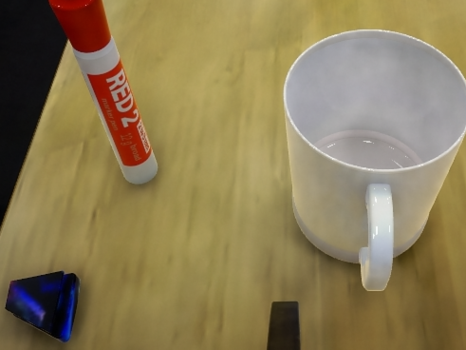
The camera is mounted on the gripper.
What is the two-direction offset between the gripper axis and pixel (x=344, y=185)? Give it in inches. left by 0.5 / up by 1.1
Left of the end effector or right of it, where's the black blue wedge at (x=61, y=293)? left
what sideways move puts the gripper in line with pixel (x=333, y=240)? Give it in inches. left by 0.6
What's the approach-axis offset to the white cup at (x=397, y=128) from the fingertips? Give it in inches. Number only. 5.2
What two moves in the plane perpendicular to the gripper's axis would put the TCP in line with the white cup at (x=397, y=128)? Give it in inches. right by 0.7 / up by 1.6
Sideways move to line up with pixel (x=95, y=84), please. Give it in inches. left by 4.5
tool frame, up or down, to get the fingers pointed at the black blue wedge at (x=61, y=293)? down
